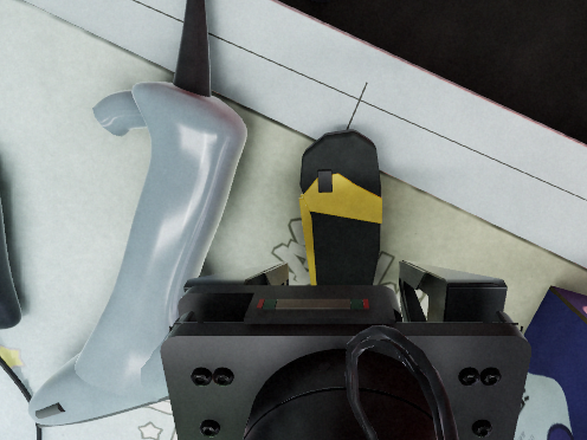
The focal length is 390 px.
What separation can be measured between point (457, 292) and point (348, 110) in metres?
0.12

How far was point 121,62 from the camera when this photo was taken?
21.2cm

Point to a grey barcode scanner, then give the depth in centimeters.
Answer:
(161, 250), 19.5 centimeters

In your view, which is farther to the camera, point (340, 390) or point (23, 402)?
point (23, 402)

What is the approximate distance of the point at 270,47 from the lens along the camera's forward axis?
0.20m

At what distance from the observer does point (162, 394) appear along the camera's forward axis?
0.703ft

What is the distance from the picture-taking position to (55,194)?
9.41 inches

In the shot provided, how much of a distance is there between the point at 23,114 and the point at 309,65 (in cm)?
15.3

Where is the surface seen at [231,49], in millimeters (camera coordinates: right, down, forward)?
(-30, -86, 205)

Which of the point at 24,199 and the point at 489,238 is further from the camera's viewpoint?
the point at 24,199

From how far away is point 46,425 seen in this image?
244mm

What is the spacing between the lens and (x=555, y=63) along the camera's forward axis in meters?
0.82

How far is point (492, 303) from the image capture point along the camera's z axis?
0.12 metres

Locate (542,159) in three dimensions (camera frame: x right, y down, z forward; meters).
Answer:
(0.141, -0.034, 0.201)

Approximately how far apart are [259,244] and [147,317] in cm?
7.1

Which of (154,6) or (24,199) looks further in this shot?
(24,199)

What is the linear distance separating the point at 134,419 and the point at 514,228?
28.9 cm

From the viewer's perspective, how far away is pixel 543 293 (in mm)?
224
